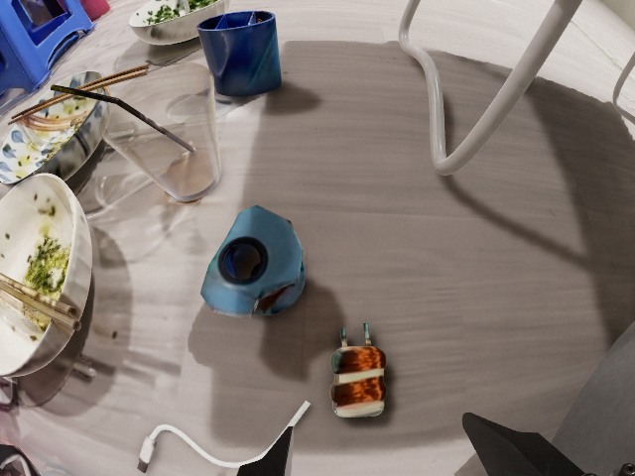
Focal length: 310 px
Operator: From this vantage point, how far off is the leftovers seen at (33,275)?
Robot: around 224 mm
Operator: the depth at the chopsticks seen at (69,312)?
Robot: around 153 mm
Operator: How far is the point at (578,461) from where the picture was taken?
Robot: around 80 mm
Operator: Of the point at (59,171) and the point at (70,7), which is a longer way from the camera?
Robot: the point at (70,7)
